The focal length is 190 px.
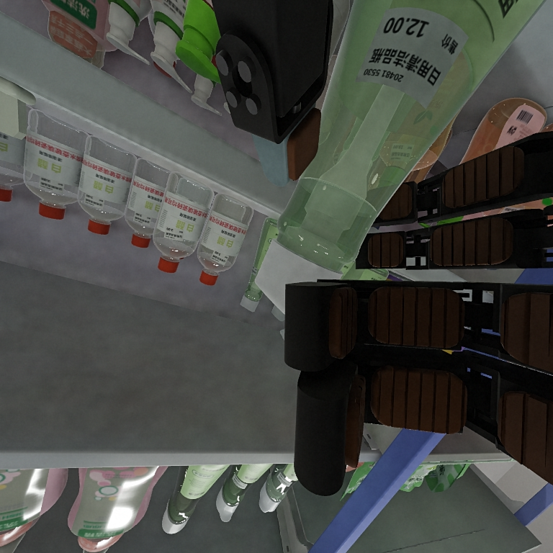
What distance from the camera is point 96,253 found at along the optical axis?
1.395ft

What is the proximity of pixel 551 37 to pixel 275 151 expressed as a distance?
41.1cm

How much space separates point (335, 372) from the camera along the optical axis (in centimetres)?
5.2

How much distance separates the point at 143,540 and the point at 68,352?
15.69 inches

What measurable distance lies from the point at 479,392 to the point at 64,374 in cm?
37.1

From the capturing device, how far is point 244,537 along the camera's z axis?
0.408 m

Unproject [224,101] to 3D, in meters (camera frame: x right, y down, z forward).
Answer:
(-0.106, -0.355, 0.390)

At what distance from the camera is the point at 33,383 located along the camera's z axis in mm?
212

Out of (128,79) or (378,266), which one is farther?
(128,79)

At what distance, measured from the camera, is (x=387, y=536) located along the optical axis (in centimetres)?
51.3

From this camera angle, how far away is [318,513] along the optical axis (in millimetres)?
497

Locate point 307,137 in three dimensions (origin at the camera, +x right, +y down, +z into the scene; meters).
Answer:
(0.011, -0.050, 0.069)

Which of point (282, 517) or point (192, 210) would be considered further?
point (282, 517)

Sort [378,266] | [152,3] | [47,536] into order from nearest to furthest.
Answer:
1. [378,266]
2. [152,3]
3. [47,536]

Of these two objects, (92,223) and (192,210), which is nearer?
(192,210)

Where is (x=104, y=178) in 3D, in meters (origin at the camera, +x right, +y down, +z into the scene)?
(-0.293, -0.168, 0.328)

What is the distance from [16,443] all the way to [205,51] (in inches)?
15.46

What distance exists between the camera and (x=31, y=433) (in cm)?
17.8

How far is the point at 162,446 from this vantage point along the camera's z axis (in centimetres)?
20.9

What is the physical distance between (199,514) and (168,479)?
97mm

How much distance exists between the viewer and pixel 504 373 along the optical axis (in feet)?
0.177

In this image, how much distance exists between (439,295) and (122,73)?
0.567m

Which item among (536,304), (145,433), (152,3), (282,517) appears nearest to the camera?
(536,304)
